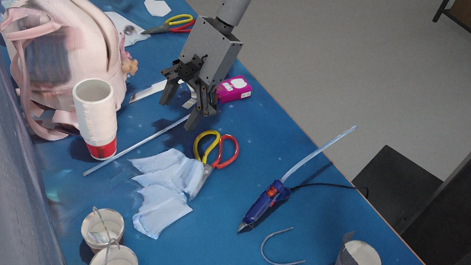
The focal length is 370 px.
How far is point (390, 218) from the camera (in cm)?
121.0
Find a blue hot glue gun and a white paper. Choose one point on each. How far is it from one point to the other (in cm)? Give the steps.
Blue hot glue gun: pixel (257, 208), depth ≈ 70.2 cm
White paper: pixel (153, 9), depth ≈ 124.7 cm
Offset across the image ≈ 63.8 cm
Depth offset = 124.7 - 70.2 = 54.5 cm
Distance = √(offset across the image² + depth offset²) = √(63.8² + 54.5²) = 83.9 cm
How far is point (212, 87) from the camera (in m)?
0.723
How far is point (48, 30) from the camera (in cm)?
70.6
